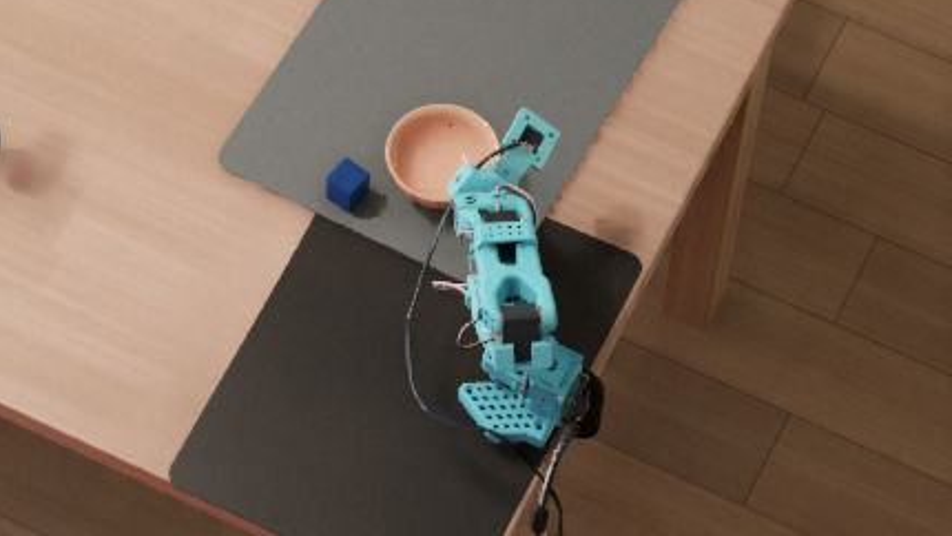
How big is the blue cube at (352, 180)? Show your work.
Actual span ≈ 4.1 cm
Opposite edges: (334, 201), (363, 168)
Apparent span = sqrt((363 - 334)^2 + (201 - 168)^2) = 44 px
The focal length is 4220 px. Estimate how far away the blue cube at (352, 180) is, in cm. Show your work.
Depth = focal length * actual span / apparent span = 4220 * 4.1 / 44 = 393.2 cm
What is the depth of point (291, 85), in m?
3.90
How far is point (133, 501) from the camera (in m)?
4.51
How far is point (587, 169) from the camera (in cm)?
386.5
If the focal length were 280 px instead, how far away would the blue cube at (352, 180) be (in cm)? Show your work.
Depth = focal length * actual span / apparent span = 280 * 4.1 / 44 = 26.1 cm
